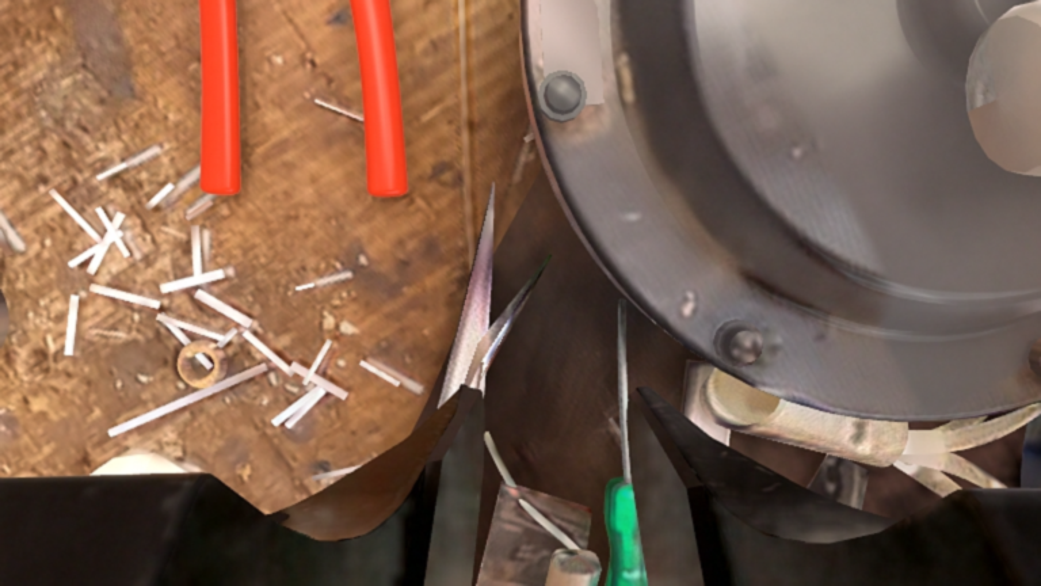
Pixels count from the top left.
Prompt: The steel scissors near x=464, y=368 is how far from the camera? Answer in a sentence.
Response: The distance from the camera to the steel scissors near x=464, y=368 is 189 millimeters.

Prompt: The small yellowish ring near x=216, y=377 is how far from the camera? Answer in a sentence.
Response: The distance from the camera to the small yellowish ring near x=216, y=377 is 190 millimeters.

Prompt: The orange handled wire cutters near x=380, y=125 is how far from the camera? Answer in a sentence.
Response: The distance from the camera to the orange handled wire cutters near x=380, y=125 is 182 millimeters.

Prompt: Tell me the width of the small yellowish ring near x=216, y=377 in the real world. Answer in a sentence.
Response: Side to side, the width of the small yellowish ring near x=216, y=377 is about 14 millimeters.

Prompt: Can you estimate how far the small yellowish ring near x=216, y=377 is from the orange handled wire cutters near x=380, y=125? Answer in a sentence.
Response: The estimated distance from the small yellowish ring near x=216, y=377 to the orange handled wire cutters near x=380, y=125 is 88 millimeters.

